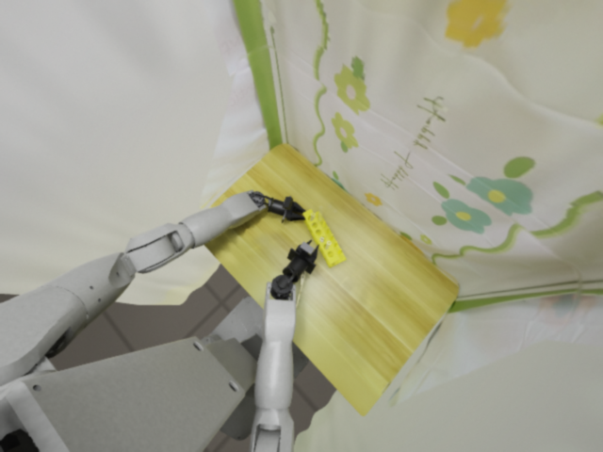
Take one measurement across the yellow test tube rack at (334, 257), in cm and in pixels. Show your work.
True size ≈ 24.6 cm
Edges: (308, 210), (338, 264)
Size in the image = √((338 - 308)² + (264 - 210)²) = 62 px
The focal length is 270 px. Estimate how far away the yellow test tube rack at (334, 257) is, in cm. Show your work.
Distance = focal length · true size / size in the image = 270 · 24.6 / 62 = 107.1 cm
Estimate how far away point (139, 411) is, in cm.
34.3
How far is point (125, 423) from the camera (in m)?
0.31
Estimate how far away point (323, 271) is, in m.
1.08
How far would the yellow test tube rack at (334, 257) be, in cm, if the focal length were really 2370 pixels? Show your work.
Distance = focal length · true size / size in the image = 2370 · 24.6 / 62 = 940.4 cm
